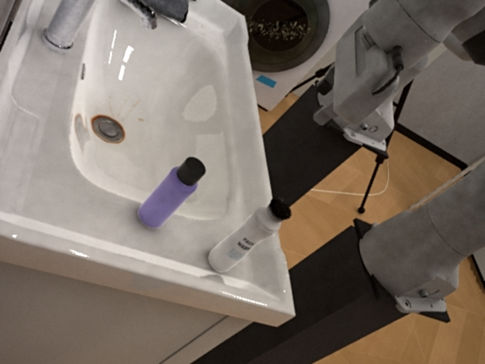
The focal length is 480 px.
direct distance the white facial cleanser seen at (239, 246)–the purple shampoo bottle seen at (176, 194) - 0.114 m.
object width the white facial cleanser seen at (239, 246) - 0.034 m.
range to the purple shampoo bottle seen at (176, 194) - 0.605 m.
